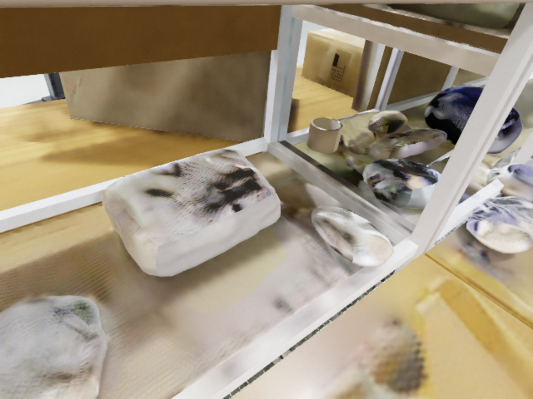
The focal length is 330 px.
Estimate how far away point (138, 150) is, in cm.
79.6
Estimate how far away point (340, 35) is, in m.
1.246
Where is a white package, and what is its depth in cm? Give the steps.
Position in the image: (236, 198)
Opposite edges: (121, 239), (260, 173)
Apparent size = sqrt((260 - 121)^2 + (239 - 173)^2) = 154 px
Physical size ≈ 25.9 cm
Distance = focal length * physical size / apparent size = 330 * 25.9 / 154 = 55.5 cm
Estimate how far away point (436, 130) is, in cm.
95.1
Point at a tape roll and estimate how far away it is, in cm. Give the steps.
Position in the image: (323, 131)
Opposite edges: (309, 131), (339, 138)
Apparent size = sqrt((339 - 309)^2 + (138 - 131)^2) = 31 px
Physical size ≈ 8.0 cm
Distance = focal length * physical size / apparent size = 330 * 8.0 / 31 = 85.2 cm
